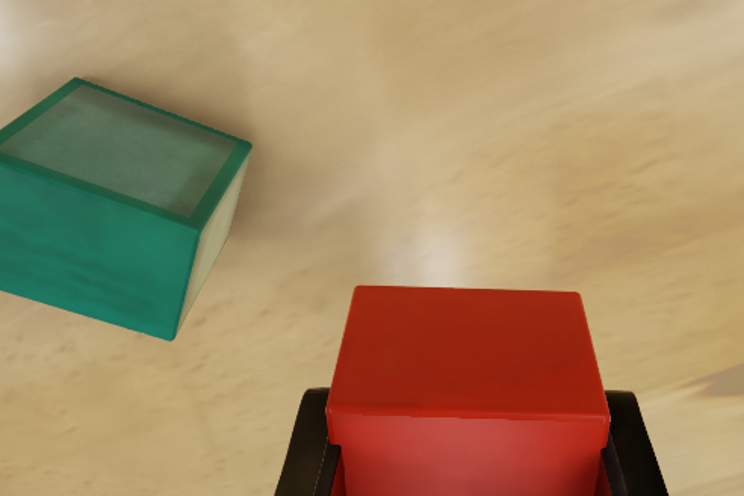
(1) How close are the fingertips to the green block at (141,217), distance-wise (cm)? Reply in plain English.
Solution: From the end effector fingertips to the green block at (141,217) it is 6.5 cm.
